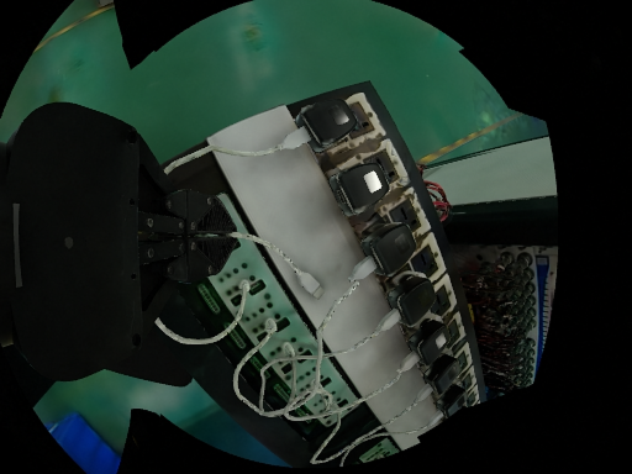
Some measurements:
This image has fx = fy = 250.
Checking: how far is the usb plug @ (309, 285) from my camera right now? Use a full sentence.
In this image, the depth of the usb plug @ (309, 285) is roughly 259 millimetres.
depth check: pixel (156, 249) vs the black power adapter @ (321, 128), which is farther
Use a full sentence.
Comparing pixel (156, 249) with the black power adapter @ (321, 128), the object at greater depth is the black power adapter @ (321, 128).
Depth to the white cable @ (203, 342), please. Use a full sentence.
In this image, the depth of the white cable @ (203, 342) is roughly 172 millimetres.
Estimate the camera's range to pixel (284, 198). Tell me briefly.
Pixel (284, 198) lies at roughly 261 millimetres from the camera.
